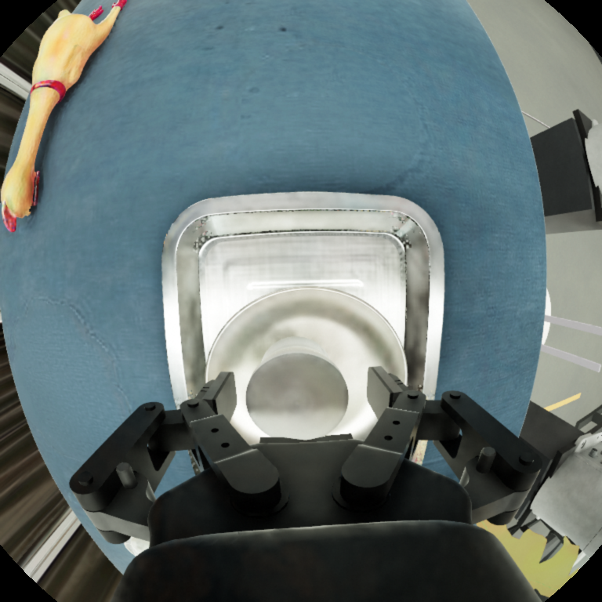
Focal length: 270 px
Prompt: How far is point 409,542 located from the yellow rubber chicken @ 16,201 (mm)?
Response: 314

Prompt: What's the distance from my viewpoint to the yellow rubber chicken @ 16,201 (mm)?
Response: 129

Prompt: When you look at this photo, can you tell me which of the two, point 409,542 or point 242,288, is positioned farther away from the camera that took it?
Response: point 242,288

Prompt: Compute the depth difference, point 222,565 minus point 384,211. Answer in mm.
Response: -140

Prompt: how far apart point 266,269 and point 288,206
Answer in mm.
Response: 44

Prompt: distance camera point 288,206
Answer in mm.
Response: 155

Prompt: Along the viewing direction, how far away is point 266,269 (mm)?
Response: 173

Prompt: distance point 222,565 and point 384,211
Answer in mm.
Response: 175

